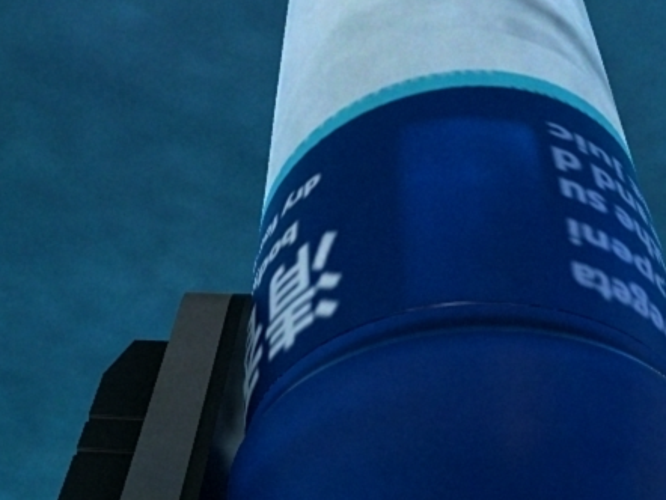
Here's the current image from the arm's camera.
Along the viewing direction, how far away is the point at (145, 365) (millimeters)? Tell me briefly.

Somewhere near 101mm.

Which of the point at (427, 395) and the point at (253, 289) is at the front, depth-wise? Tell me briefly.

That would be the point at (427, 395).

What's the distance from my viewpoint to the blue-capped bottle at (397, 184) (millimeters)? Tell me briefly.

96mm.

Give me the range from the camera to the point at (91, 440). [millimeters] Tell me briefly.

It's roughly 94mm from the lens.

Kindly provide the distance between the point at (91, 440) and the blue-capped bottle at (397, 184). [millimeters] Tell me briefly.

They're about 38mm apart.

